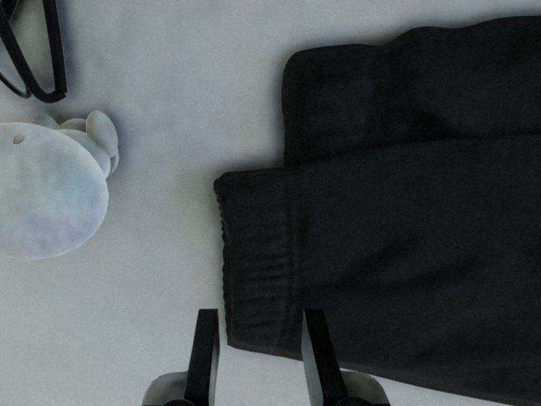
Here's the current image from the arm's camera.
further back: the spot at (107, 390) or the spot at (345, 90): the spot at (107, 390)
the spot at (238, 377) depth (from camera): 9.0 inches
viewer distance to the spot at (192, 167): 5.7 inches
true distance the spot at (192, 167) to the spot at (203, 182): 0.3 inches
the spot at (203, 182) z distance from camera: 5.8 inches
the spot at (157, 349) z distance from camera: 8.5 inches
